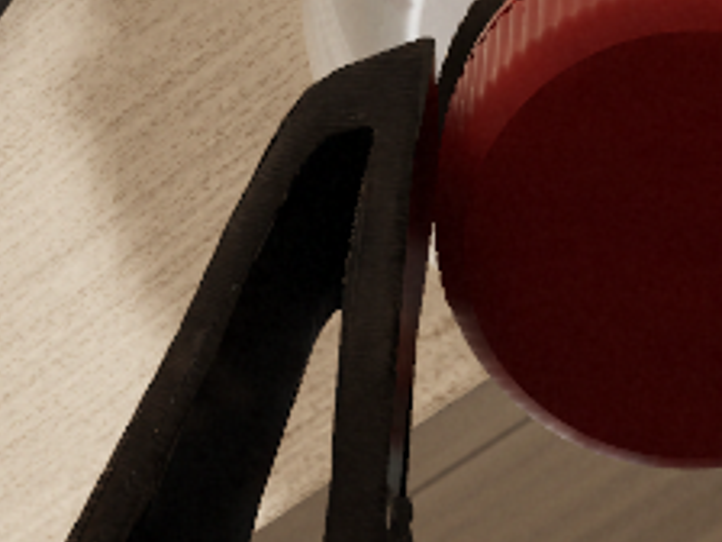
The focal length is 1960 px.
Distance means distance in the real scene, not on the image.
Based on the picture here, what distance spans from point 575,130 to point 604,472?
1.17 m

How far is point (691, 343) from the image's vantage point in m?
0.11

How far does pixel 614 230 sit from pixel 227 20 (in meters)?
0.25

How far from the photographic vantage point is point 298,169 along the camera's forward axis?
0.11 meters

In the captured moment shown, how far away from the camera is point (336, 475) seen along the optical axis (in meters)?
0.09

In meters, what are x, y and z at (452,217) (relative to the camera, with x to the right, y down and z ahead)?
(0.005, -0.003, 0.112)

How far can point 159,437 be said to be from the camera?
0.09 m

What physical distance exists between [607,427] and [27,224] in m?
0.28

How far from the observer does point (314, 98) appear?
0.371 ft

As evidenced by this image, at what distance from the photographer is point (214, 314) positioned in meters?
0.10

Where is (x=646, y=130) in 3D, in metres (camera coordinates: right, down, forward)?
(0.016, -0.008, 0.107)

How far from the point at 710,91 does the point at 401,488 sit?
0.092ft

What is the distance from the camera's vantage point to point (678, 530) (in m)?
1.27

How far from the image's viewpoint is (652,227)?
0.11 metres

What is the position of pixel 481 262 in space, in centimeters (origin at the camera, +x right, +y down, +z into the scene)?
(0.7, 0.0, 11.2)

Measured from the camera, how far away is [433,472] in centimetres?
127.2
